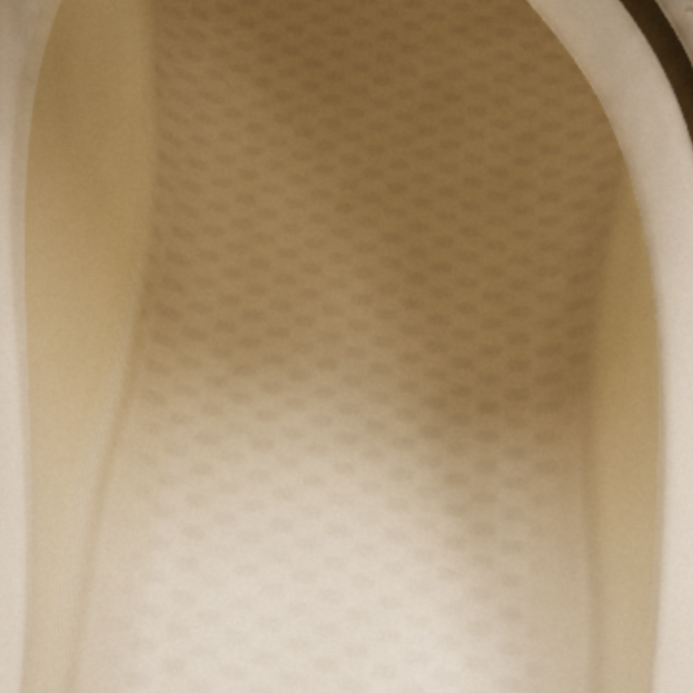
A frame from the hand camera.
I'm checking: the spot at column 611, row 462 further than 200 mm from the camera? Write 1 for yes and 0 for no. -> 0
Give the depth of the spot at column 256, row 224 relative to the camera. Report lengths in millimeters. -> It's about 150 mm away.
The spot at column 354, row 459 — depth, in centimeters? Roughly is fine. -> 13 cm, roughly.
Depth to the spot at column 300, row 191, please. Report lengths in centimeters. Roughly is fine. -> The camera is 15 cm from the spot at column 300, row 191.
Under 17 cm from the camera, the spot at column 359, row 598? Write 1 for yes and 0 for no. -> 1
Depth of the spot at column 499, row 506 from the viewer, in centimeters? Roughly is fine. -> Roughly 13 cm from the viewpoint.
